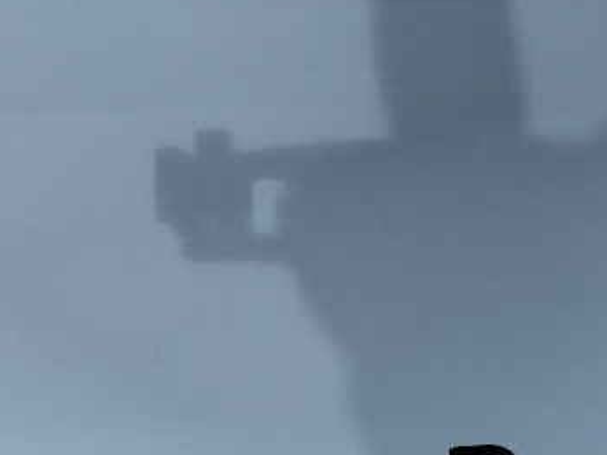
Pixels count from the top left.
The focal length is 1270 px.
The point at (x=294, y=357) — depth? Use a full sentence.
The distance from the camera to the point at (x=294, y=357) comes out to 0.379 metres.
How far apart are the point at (x=600, y=315) and the point at (x=305, y=35) in real space, point to point? Answer in a sentence.
In the real scene, the point at (x=600, y=315) and the point at (x=305, y=35) are separated by 0.123 metres, point to point.
What distance is there between the point at (x=294, y=357) and the point at (x=599, y=294)? Answer in a sentence.
As the crow flies, the point at (x=294, y=357) to the point at (x=599, y=294) is 0.091 metres.
